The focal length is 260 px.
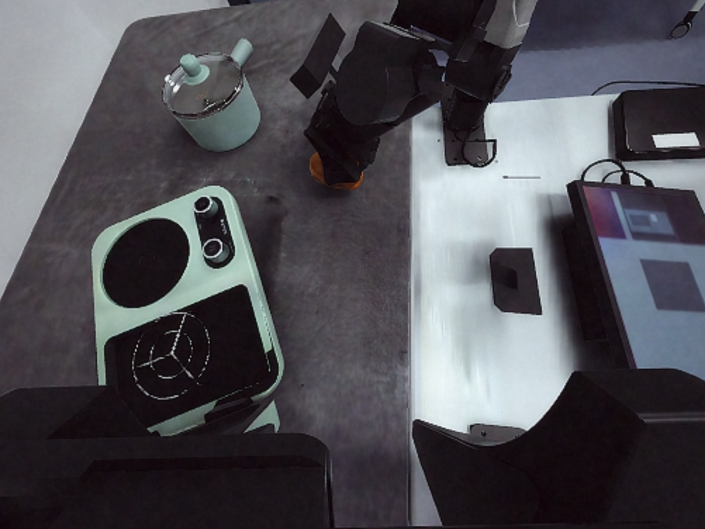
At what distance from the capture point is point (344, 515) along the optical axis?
0.33 m

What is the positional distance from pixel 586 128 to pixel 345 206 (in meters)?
0.43

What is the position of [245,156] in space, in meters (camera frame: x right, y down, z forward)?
(-0.227, -0.222, 0.523)

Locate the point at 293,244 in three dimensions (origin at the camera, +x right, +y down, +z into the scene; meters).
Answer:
(-0.110, -0.036, 0.454)

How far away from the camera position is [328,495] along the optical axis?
34mm

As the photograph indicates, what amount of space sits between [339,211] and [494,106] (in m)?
0.35

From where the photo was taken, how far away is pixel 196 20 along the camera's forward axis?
0.69 meters

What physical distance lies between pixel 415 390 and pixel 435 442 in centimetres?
28.5

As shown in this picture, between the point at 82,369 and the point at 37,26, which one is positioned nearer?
the point at 82,369

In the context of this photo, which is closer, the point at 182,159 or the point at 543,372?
the point at 543,372

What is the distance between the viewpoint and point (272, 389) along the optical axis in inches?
13.09

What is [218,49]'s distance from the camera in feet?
2.10

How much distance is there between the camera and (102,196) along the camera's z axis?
0.52 m

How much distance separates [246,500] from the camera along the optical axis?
0.03 metres

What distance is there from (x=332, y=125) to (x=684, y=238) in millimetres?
480

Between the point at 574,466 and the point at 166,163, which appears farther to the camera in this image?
the point at 166,163

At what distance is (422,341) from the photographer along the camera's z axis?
0.39 meters
